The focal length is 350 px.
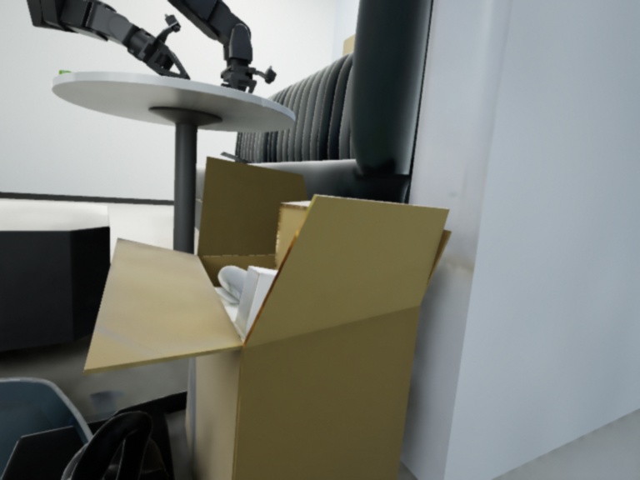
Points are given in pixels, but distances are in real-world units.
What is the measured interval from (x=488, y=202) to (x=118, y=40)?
3.068 ft

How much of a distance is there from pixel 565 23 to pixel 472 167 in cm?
19.3

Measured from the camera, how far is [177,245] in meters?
0.83

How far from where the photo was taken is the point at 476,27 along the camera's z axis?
1.285 ft

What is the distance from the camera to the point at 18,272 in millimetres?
597

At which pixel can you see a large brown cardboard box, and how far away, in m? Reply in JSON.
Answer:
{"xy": [332, 281], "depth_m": 0.282}

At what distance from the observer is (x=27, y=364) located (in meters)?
0.66

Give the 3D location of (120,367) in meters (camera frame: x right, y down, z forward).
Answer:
(-0.104, 0.066, 0.183)

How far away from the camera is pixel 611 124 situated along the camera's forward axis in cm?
47.4

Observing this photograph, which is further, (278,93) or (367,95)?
(278,93)

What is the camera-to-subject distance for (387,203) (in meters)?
0.29

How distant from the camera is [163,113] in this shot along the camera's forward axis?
752 millimetres

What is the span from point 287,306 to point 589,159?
45.7cm

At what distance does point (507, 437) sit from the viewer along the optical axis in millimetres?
485

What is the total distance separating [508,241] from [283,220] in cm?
27.8

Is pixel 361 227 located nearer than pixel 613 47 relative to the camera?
Yes

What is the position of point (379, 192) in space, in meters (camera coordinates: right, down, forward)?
(0.092, -0.074, 0.543)

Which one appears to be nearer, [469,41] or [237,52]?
[469,41]
